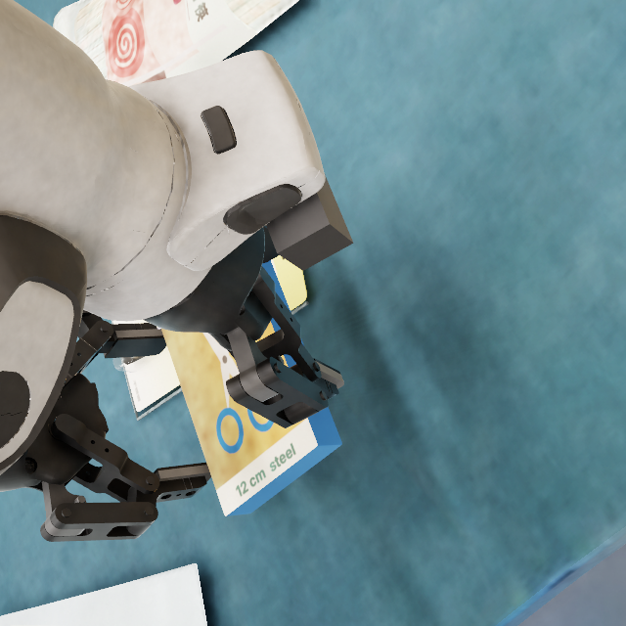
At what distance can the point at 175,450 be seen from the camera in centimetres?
81.2

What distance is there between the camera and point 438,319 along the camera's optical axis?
2.189ft

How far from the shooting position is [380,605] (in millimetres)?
679

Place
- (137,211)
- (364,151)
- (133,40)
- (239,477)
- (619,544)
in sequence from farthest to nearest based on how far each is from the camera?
1. (133,40)
2. (364,151)
3. (239,477)
4. (619,544)
5. (137,211)

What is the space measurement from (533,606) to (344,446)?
0.149m

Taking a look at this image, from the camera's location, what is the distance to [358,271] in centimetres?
71.1

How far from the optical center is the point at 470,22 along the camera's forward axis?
2.193 ft

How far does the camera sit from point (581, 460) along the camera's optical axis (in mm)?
599

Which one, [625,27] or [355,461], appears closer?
[625,27]

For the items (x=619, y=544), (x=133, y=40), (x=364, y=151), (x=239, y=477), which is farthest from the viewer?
(x=133, y=40)

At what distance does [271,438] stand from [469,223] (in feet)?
0.537

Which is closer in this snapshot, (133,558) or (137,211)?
(137,211)

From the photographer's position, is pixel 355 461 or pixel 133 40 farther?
pixel 133 40

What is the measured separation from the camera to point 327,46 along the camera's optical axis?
0.744m

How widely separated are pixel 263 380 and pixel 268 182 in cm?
11.3

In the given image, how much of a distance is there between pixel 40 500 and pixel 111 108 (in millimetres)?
566

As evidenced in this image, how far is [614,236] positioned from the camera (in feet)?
1.956

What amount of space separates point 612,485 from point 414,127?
24.0 cm

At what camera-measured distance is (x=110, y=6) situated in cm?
85.0

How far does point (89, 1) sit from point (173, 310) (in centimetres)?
46.8

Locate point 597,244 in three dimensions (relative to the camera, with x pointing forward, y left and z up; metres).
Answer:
(0.603, -0.147, 0.036)

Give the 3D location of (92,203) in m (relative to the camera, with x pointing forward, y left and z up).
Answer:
(0.412, 0.078, 0.038)

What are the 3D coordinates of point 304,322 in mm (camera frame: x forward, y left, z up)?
(738, 5, -6)
